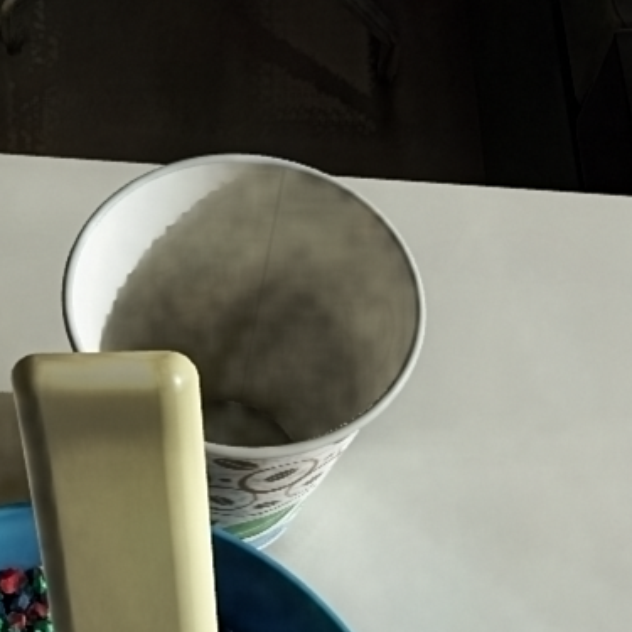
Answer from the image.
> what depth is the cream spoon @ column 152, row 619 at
Around 71 millimetres
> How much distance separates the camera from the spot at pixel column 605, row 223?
Around 443 millimetres
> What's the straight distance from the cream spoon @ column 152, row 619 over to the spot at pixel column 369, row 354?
Around 231 millimetres
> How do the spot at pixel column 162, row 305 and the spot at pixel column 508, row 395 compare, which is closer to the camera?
The spot at pixel column 162, row 305
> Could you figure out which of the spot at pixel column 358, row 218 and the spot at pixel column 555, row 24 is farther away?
The spot at pixel column 555, row 24
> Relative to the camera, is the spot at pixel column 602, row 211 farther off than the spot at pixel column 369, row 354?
Yes
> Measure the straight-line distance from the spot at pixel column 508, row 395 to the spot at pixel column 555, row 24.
Around 774 millimetres
